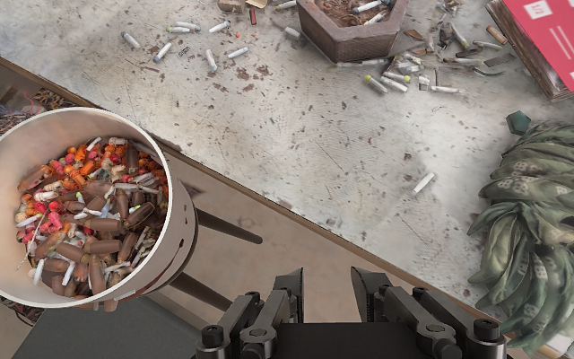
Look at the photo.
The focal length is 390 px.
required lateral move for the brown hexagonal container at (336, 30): right
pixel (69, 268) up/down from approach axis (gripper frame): 5cm down
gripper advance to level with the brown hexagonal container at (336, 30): 16cm
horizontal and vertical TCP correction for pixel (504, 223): 15cm to the right / 1cm up
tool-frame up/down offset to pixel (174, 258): 5cm down
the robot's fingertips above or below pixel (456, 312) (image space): above
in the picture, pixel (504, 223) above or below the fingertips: above
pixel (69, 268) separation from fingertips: 30cm
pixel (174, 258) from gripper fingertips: 25cm
